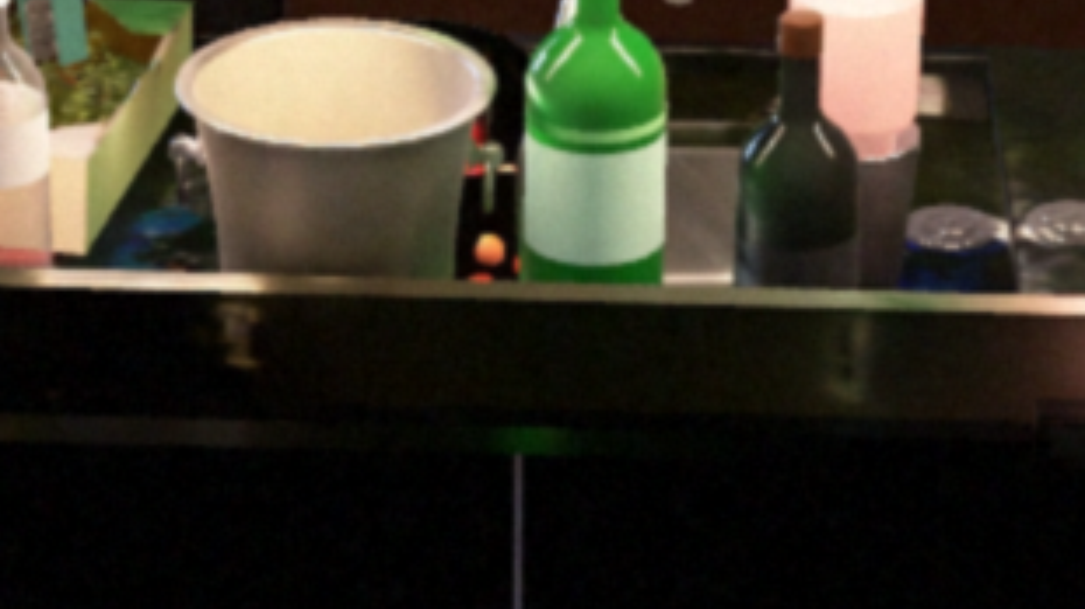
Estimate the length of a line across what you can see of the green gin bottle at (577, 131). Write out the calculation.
True size ≈ 9.8 cm
Opposite edges: (525, 131), (665, 131)
Size in pixels = 665 − 525 = 140 px
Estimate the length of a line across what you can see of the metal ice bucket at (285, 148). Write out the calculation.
True size ≈ 23.9 cm
Opposite edges: (168, 144), (503, 153)
Size in pixels = √((503 − 168)² + (153 − 144)²) = 335 px
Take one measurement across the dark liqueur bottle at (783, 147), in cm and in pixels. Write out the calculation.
True size ≈ 8.2 cm
Opposite edges: (742, 146), (857, 151)
Size in pixels = √((857 − 742)² + (151 − 146)²) = 115 px
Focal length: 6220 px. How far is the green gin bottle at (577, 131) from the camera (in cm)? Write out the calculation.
Depth = focal length × true size / size in pixels = 6220 × 9.8 / 140 = 435.4 cm
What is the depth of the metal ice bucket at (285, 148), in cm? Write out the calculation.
Depth = focal length × true size / size in pixels = 6220 × 23.9 / 335 = 443.8 cm
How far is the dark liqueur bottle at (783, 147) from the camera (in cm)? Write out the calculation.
Depth = focal length × true size / size in pixels = 6220 × 8.2 / 115 = 443.5 cm
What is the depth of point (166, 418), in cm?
440.1
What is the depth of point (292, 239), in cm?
439.0
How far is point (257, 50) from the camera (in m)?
4.508
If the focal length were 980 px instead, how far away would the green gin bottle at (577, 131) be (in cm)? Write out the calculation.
Depth = focal length × true size / size in pixels = 980 × 9.8 / 140 = 68.6 cm
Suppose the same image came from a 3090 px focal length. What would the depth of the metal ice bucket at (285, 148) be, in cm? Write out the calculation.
Depth = focal length × true size / size in pixels = 3090 × 23.9 / 335 = 220.5 cm
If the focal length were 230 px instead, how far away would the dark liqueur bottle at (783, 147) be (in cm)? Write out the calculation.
Depth = focal length × true size / size in pixels = 230 × 8.2 / 115 = 16.4 cm
